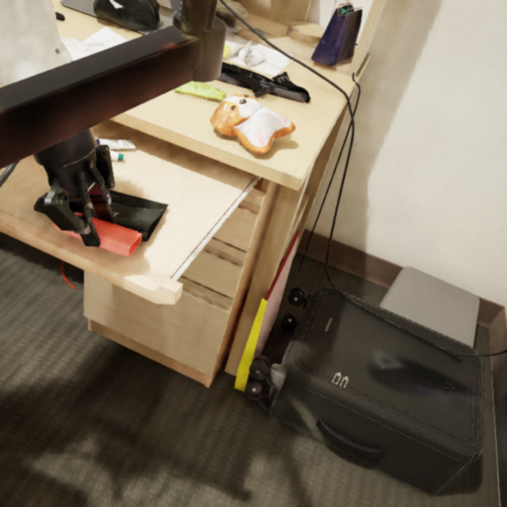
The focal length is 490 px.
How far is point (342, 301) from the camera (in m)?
1.417
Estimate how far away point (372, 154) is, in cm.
159.1
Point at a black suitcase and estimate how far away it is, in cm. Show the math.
Position in the image: (377, 375)
Edges: (289, 344), (484, 439)
Span in the image = √((484 - 289)² + (439 - 344)²) = 217 px
Physical span ≈ 50.6 cm
Distance from the camera = focal length · physical span / span in the image = 490 · 50.6 / 217 = 114.3 cm
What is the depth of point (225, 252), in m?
1.035
